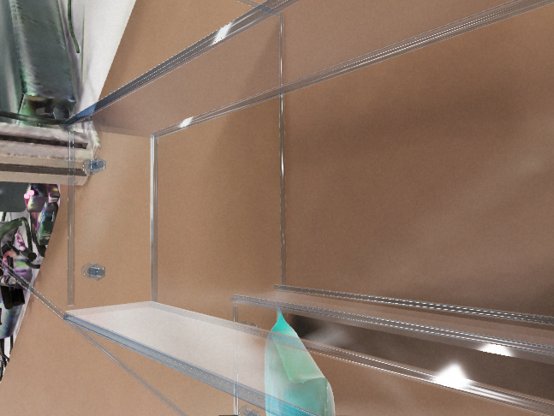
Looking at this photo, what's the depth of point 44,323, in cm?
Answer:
It's 60.0 cm away.
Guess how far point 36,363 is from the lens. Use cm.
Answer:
Approximately 62.5 cm.
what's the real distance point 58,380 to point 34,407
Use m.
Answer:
Approximately 0.123 m.
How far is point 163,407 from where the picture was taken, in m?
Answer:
Estimated at 0.345 m.
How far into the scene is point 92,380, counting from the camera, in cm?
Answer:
Point 92,380 sits about 46.1 cm away.
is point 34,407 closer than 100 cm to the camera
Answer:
yep
